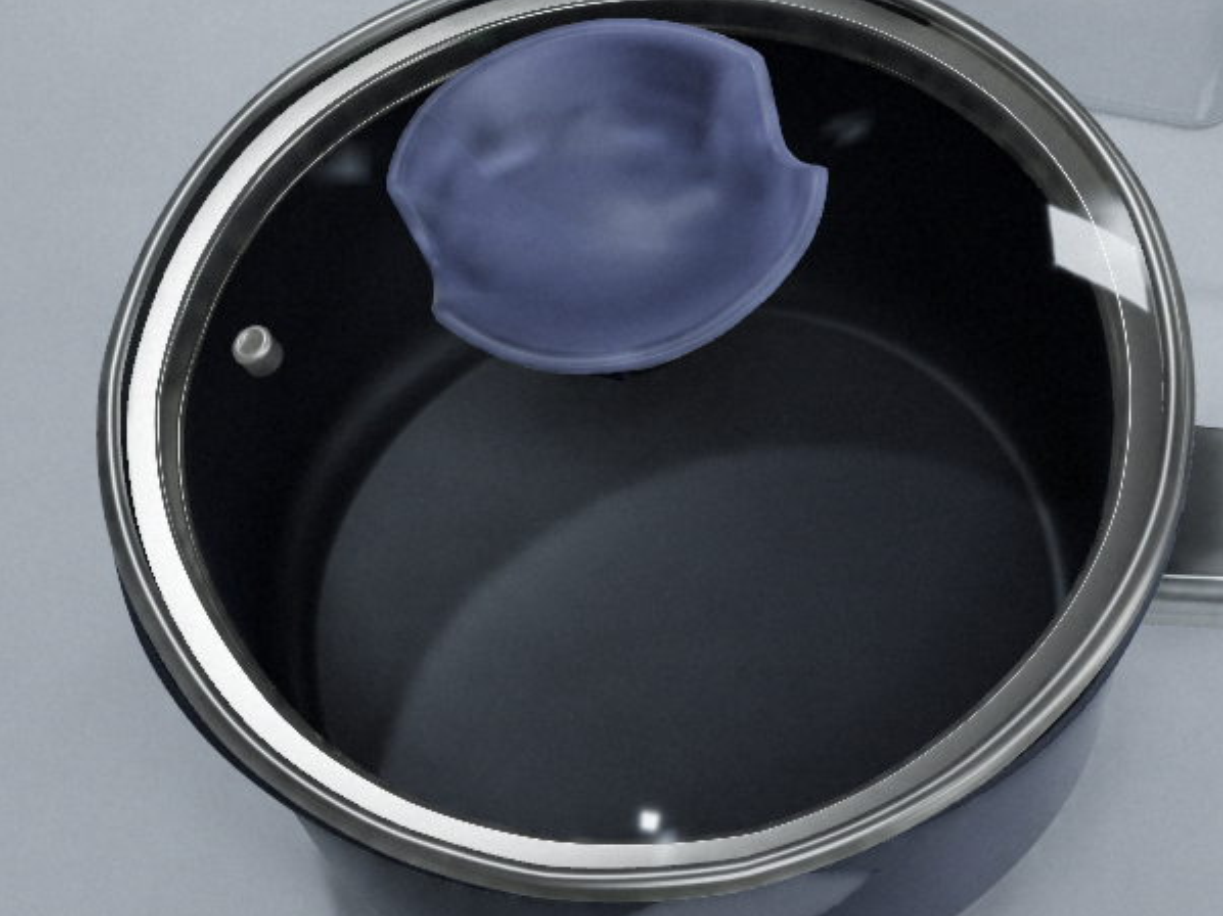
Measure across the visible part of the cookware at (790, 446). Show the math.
True span ~ 16.3 cm
Edge pixels: (96, 446), (1191, 446)
Span in pixels = 1191 - 96 = 1095 px
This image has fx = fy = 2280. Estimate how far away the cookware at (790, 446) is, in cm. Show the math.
Distance from the camera = focal length * true span / span in pixels = 2280 * 16.3 / 1095 = 33.9 cm
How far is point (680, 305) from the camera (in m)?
0.307
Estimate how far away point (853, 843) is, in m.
0.306
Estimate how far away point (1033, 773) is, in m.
0.354
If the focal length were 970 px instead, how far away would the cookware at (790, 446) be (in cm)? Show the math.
Distance from the camera = focal length * true span / span in pixels = 970 * 16.3 / 1095 = 14.4 cm
